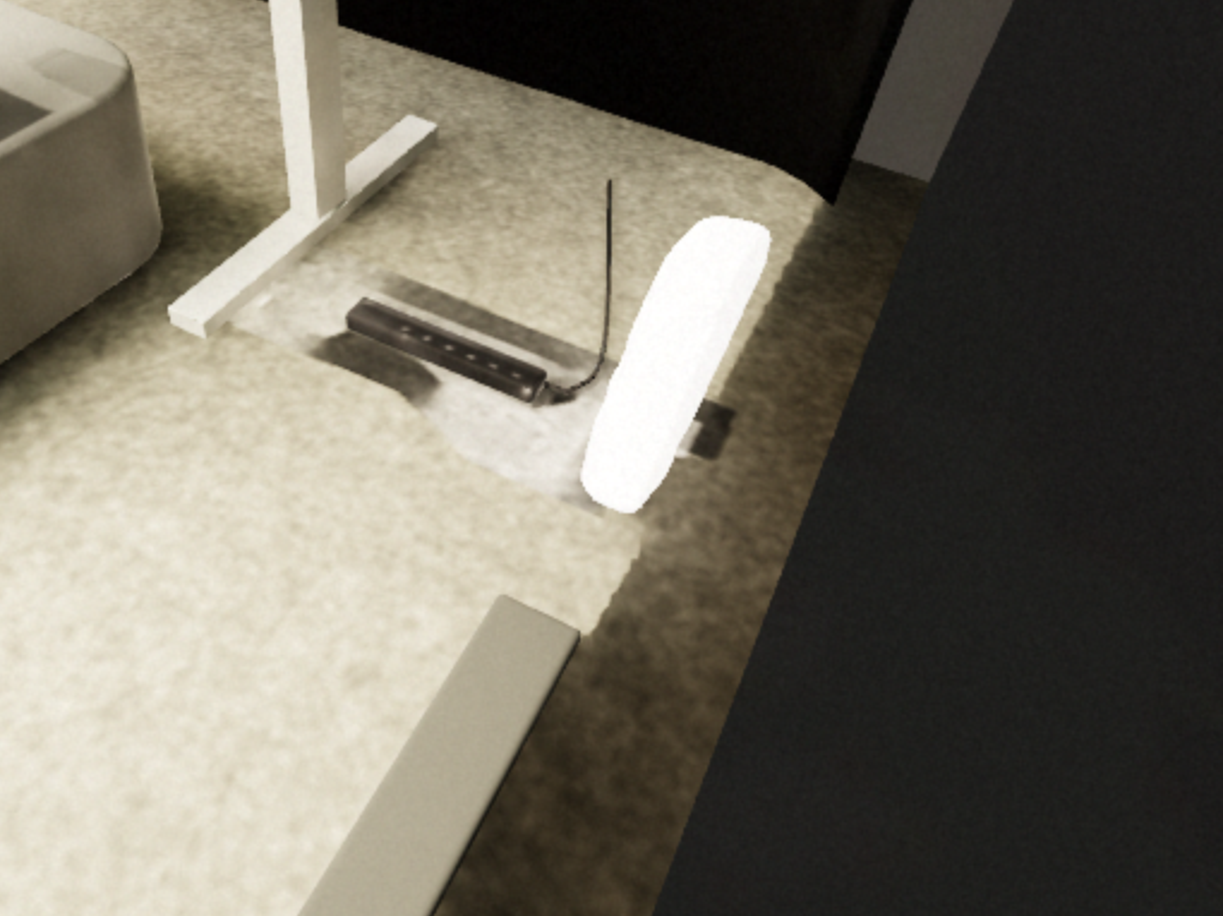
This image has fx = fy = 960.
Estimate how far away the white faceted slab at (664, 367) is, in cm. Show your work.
Actual span ≈ 33.6 cm
Endpoints: (601, 503), (735, 218)
Span in the image = √((735 − 601)² + (503 − 218)²) = 315 px
Distance = focal length × actual span ÷ span in the image = 960 × 33.6 ÷ 315 = 102.4 cm
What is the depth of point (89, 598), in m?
1.051
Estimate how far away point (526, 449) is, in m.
1.244
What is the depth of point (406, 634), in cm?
105.0
